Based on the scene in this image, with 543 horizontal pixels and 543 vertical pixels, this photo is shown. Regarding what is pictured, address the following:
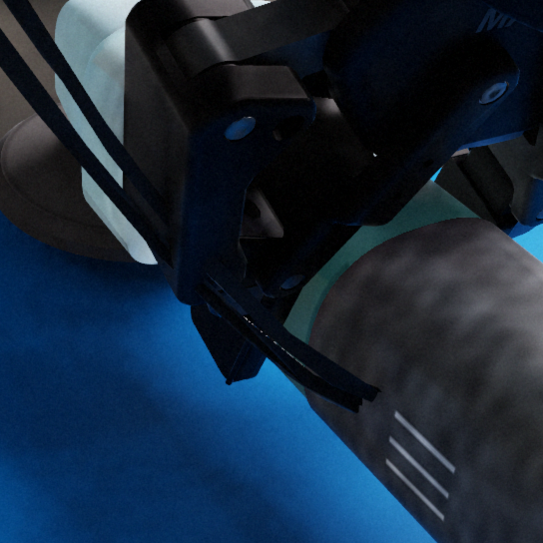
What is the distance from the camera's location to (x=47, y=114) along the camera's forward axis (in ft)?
0.81

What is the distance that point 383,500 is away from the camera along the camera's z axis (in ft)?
1.07

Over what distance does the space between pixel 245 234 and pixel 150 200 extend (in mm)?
26

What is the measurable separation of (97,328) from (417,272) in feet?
0.38

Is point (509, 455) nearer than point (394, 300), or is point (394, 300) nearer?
point (509, 455)

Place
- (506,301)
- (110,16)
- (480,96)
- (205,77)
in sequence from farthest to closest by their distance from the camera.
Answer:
(110,16) → (506,301) → (480,96) → (205,77)

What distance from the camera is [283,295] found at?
11.37 inches

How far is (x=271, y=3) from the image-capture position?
0.787 ft

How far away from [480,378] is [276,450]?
0.279ft

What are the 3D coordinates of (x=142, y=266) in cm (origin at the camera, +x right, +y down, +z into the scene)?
(-3.5, -0.1, 39.7)

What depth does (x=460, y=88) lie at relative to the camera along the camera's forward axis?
0.25 m

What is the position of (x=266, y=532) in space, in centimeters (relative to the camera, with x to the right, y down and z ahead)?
(-0.1, 5.7, 31.8)

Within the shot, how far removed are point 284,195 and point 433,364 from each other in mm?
43

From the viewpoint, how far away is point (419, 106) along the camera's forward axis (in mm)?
259

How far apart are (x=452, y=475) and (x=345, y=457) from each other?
0.239 ft

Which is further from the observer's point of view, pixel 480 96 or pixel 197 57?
pixel 480 96

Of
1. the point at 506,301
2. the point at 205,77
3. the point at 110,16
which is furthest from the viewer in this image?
the point at 110,16

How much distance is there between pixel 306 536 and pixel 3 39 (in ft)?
0.44

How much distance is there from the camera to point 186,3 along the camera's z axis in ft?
0.78

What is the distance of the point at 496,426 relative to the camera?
260mm

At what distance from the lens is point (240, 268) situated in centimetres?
27.0

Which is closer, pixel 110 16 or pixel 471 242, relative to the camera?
pixel 471 242

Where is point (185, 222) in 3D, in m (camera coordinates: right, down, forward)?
(-0.015, -0.008, 0.249)
